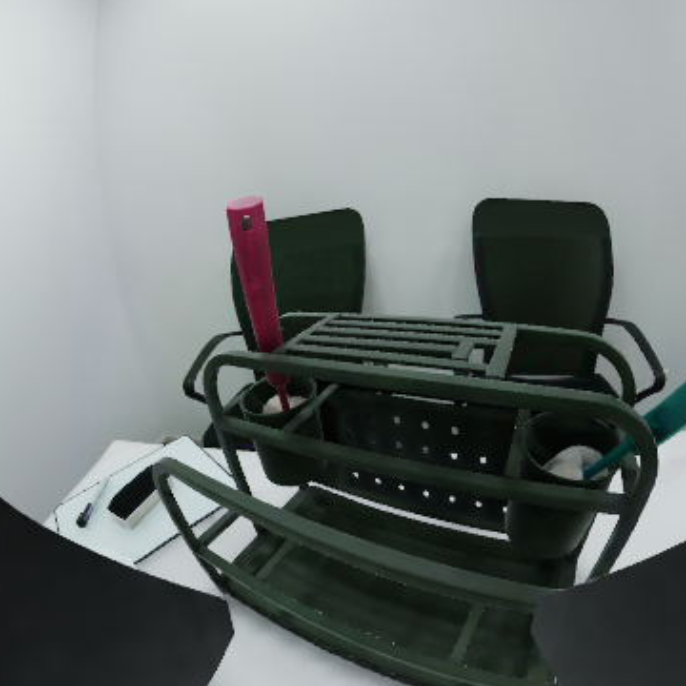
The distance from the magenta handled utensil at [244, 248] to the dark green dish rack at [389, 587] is 33.2 centimeters.
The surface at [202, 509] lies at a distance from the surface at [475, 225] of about 102.9 centimeters.
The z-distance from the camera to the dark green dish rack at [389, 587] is 31.2 centimeters.
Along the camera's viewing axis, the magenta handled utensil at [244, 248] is 20.8 centimeters out.
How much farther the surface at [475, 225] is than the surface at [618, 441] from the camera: 85.6 centimeters.
